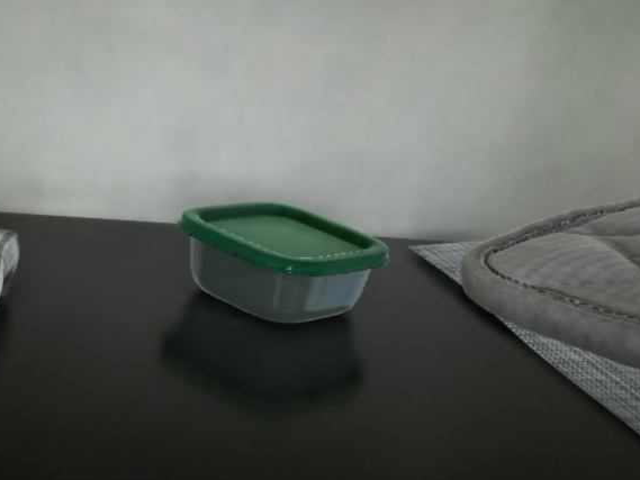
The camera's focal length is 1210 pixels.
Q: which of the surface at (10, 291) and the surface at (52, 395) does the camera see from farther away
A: the surface at (10, 291)
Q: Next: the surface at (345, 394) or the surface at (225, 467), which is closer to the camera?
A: the surface at (225, 467)
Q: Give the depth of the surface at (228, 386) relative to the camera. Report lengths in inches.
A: about 19.5 in
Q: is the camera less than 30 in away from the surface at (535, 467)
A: yes
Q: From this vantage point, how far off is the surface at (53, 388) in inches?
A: about 18.1 in
